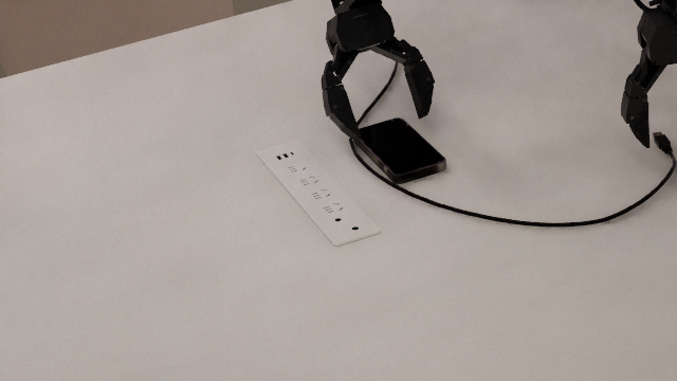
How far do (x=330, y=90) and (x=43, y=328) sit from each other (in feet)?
1.711

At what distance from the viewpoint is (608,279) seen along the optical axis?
2.035 metres

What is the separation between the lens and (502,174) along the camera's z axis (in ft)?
7.467

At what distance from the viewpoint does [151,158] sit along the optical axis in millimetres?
2419

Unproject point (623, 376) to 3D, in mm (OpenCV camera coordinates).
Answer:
(308, 201, 1872)

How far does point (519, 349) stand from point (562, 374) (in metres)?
0.066

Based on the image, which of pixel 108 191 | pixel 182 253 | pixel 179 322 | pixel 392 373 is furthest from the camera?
pixel 108 191

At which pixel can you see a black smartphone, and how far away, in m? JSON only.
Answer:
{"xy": [395, 142], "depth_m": 2.352}

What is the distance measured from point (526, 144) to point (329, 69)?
11.20 inches

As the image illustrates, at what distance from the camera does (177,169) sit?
238.2cm

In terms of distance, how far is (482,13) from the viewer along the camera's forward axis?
2.717 meters

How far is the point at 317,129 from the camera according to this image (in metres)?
2.440

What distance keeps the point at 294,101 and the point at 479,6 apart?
0.393 metres

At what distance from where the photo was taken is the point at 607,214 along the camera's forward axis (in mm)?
2162

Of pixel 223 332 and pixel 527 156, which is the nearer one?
pixel 223 332

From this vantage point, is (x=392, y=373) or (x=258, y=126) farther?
(x=258, y=126)

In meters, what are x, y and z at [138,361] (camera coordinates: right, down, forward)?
(-0.231, 0.197, 1.995)

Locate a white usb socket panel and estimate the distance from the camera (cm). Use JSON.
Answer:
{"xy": [319, 193], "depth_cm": 227.7}

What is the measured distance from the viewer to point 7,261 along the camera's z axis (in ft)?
7.277
